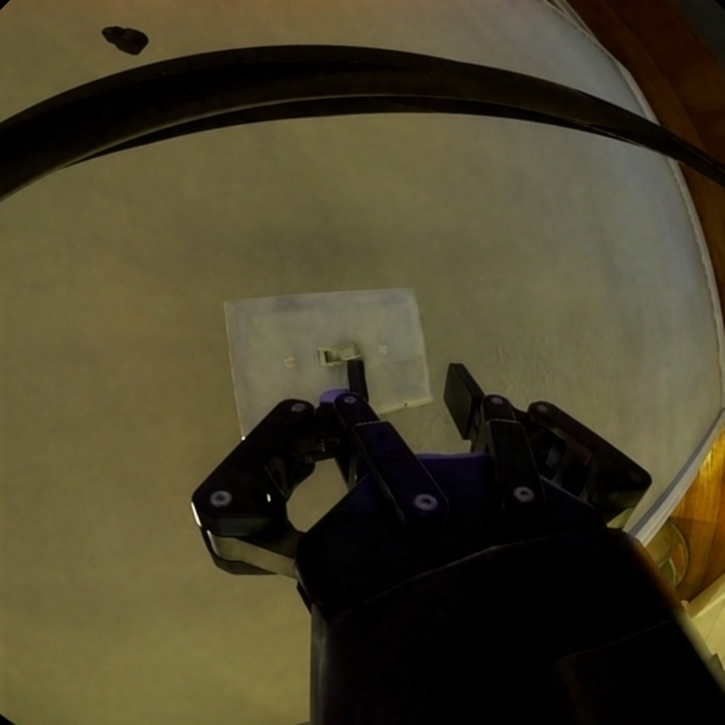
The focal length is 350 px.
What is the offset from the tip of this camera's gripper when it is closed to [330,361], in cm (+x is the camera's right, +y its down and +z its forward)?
(-4.0, -1.0, 3.4)

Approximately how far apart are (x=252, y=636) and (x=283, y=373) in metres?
0.182

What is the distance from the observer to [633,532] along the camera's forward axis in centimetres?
35.0

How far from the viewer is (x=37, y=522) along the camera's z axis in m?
0.132

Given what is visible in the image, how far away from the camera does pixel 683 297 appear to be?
518mm

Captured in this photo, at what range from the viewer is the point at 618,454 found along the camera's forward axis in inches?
3.71

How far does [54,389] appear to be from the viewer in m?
0.147

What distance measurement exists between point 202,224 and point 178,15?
10.25 inches

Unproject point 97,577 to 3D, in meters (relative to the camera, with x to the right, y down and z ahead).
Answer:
(-0.165, 0.134, 0.143)

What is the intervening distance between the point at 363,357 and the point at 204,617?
0.662 ft

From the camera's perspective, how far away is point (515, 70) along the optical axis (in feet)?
1.163

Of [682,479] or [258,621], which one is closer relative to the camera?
[258,621]

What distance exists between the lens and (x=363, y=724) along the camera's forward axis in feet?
0.087

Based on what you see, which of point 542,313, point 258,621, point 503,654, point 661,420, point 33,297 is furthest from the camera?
point 661,420

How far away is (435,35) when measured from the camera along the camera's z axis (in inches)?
11.74

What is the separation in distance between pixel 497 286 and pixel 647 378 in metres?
0.335

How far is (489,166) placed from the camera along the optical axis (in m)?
0.291

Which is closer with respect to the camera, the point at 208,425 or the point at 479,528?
the point at 479,528

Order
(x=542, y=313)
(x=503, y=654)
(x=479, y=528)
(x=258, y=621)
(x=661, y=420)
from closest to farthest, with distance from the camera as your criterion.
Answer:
(x=503, y=654)
(x=479, y=528)
(x=258, y=621)
(x=542, y=313)
(x=661, y=420)

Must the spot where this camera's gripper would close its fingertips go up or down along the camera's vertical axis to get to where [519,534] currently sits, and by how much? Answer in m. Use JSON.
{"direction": "down", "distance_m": 0.032}

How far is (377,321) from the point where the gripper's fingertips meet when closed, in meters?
0.060

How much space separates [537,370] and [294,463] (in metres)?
0.245

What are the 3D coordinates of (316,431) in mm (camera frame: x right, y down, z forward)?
(-16, 24, 117)

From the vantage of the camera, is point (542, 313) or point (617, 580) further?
point (542, 313)

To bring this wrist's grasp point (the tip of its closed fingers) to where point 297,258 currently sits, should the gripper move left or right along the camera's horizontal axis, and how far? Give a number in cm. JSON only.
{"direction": "left", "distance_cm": 6.2}

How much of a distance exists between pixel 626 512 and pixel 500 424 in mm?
54

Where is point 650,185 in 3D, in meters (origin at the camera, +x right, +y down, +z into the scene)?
(0.648, -0.398, 0.522)
